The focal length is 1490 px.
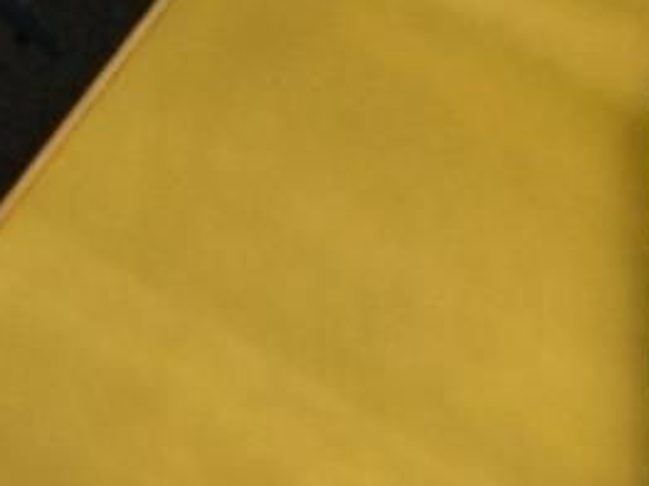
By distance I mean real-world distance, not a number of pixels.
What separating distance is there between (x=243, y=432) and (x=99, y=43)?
0.953 m

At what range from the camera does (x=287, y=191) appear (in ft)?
0.802

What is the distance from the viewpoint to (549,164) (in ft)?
0.792

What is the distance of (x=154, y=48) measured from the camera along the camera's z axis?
0.850 feet

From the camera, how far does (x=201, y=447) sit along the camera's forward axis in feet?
0.747

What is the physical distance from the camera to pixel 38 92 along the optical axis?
1138 mm

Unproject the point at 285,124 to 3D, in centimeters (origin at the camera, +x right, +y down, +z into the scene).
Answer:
(-0.6, -1.9, 25.0)

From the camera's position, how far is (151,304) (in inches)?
9.40

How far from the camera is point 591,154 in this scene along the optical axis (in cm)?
24.1

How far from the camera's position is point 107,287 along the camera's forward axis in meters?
0.241

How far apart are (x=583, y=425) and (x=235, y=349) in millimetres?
55

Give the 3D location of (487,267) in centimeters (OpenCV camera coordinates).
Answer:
(2.6, 0.4, 23.5)

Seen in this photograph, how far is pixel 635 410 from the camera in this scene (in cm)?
22.2

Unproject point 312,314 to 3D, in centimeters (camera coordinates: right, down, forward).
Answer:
(-0.2, 1.1, 23.5)
